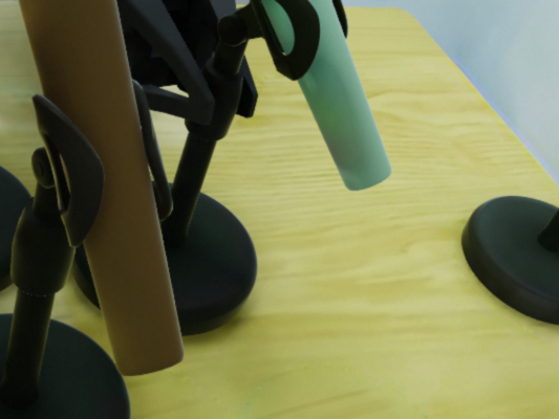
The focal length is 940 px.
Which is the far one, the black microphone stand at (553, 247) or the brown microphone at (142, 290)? The black microphone stand
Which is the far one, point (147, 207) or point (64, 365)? Point (64, 365)
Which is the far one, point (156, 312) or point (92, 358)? Point (92, 358)
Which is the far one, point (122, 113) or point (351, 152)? Point (351, 152)
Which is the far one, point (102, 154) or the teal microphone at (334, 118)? The teal microphone at (334, 118)
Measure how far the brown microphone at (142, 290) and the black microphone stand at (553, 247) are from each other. Around 0.399 metres
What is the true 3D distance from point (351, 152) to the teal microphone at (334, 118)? Around 0.018 metres
